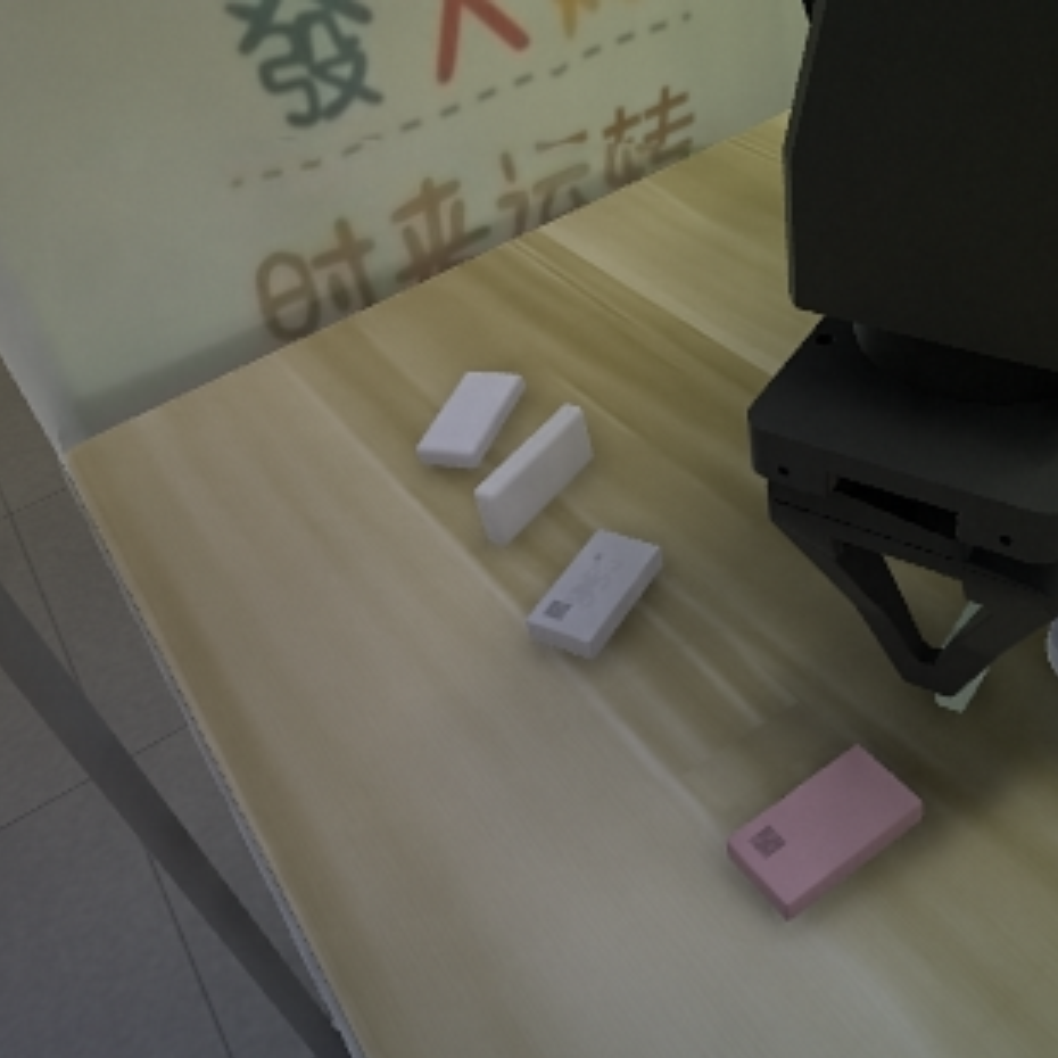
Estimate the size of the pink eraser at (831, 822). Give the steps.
Actual size ≈ 4.5 cm
Endpoints: (753, 883), (893, 775)
Apparent size = √((893 − 753)² + (883 − 775)²) = 177 px
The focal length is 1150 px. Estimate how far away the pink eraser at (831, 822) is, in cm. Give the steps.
Depth = focal length × actual size / apparent size = 1150 × 4.5 / 177 = 29.2 cm
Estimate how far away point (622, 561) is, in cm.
35.9
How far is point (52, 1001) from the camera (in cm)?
111.9
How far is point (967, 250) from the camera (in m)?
0.19
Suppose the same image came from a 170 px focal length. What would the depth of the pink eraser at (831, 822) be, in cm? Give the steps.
Depth = focal length × actual size / apparent size = 170 × 4.5 / 177 = 4.3 cm
